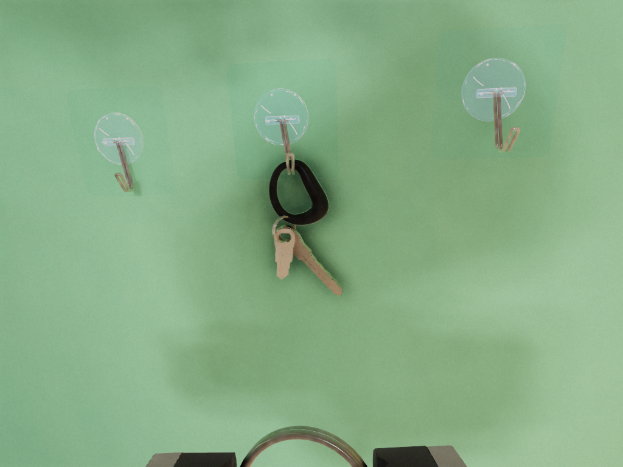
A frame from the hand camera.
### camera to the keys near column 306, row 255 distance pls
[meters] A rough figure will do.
Somewhere near 0.22 m.

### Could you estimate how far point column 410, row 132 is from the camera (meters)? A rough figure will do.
It's roughly 0.20 m from the lens.

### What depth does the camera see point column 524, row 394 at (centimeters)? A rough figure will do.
It's 24 cm away.

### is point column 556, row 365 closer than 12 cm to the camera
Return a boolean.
False

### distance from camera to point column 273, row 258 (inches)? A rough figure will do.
Somewhere near 9 in.

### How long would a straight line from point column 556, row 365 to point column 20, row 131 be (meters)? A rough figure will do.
Close to 0.31 m.

